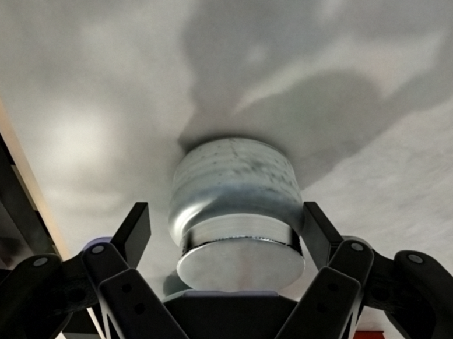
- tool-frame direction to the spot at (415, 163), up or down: Up
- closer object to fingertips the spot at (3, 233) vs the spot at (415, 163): The spot at (415, 163)
